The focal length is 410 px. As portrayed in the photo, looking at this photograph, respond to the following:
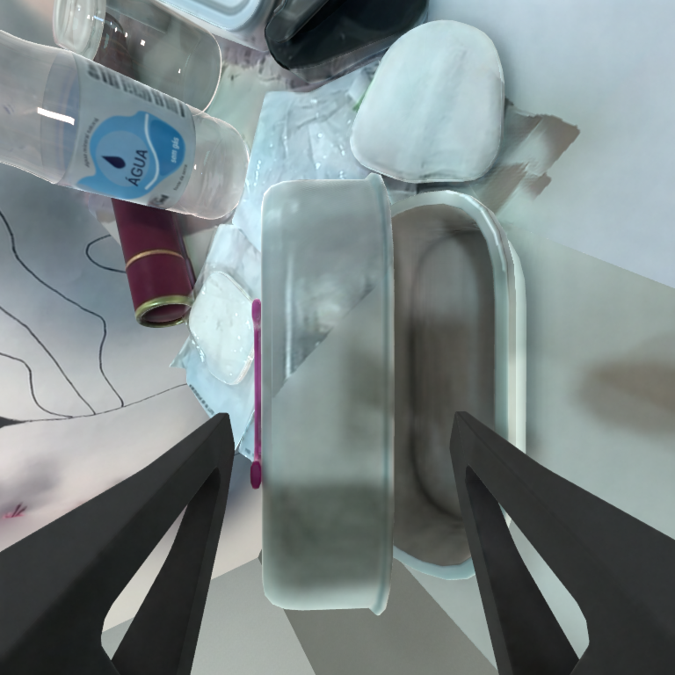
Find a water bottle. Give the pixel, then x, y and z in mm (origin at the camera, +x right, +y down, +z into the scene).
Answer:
[205,164], at (-83, -108, 256)

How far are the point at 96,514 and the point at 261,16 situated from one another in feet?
0.931

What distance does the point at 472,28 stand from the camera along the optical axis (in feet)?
0.538

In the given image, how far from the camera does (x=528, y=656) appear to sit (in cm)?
8.2

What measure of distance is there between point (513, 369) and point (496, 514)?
5.6 centimetres

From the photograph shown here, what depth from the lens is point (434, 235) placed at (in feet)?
0.611

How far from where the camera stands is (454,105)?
0.169m

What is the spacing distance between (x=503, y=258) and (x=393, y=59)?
0.113m

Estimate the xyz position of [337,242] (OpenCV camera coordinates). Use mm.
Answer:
(0, -26, 113)

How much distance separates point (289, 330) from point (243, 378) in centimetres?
18.3

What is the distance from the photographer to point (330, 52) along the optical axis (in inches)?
8.60

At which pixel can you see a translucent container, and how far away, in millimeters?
(352, 301), 113 millimeters

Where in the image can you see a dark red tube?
(156, 234)

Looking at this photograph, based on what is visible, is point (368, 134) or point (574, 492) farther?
point (368, 134)

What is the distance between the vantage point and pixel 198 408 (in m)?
0.904

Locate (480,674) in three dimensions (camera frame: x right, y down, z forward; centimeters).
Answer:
(32.9, 77.6, 94.1)

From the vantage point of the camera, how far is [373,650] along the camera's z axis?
3.739 ft

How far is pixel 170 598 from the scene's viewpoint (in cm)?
8.8

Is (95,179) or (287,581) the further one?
(95,179)

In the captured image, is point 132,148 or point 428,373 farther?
point 132,148
